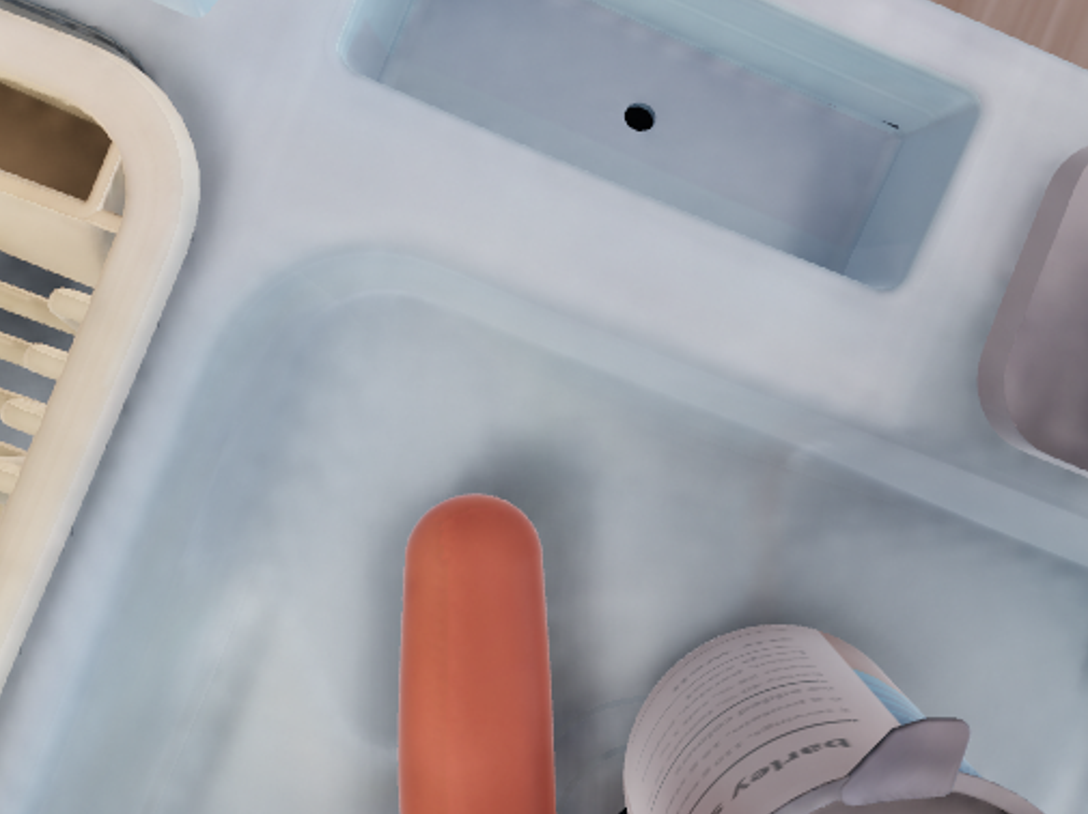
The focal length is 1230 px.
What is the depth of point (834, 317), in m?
0.194
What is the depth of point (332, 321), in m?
0.223
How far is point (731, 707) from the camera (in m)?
0.213
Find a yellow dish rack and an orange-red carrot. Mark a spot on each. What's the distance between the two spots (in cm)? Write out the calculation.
Yellow dish rack: at (46, 177), depth ≈ 20.7 cm
Orange-red carrot: at (494, 601), depth ≈ 21.7 cm
Gap across the image ≈ 10.4 cm
Depth gap = 21.7 - 20.7 = 1.0 cm
Straight-line distance = √(gap across the image² + depth gap²) = √(10.4² + 1.0²) = 10.4 cm
